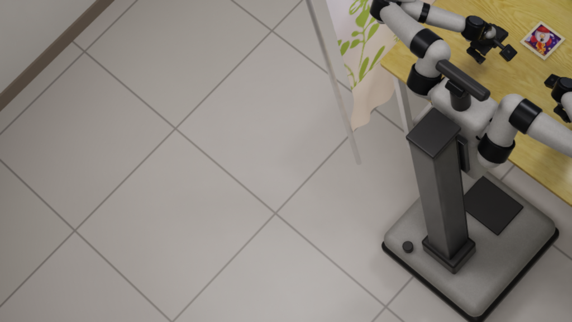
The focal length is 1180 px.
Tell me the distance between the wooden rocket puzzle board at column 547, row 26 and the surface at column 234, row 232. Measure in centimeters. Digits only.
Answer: 152
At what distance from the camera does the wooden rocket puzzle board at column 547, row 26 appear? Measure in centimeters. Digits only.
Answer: 407
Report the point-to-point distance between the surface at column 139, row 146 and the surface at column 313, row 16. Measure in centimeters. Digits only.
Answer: 152
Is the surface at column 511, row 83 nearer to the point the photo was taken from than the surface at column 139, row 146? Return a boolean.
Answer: True
